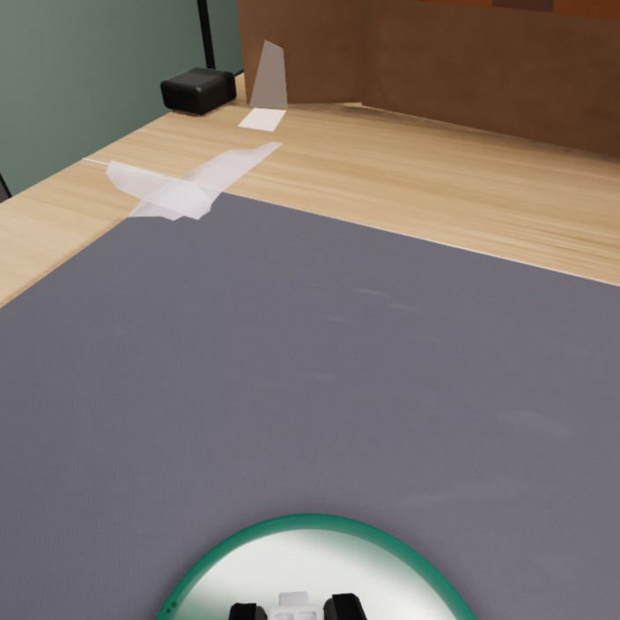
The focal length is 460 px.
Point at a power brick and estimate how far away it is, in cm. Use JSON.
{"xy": [220, 88], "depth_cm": 38.4}
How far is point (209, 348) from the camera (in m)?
0.191
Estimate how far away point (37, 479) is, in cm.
15.3
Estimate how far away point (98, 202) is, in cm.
28.7
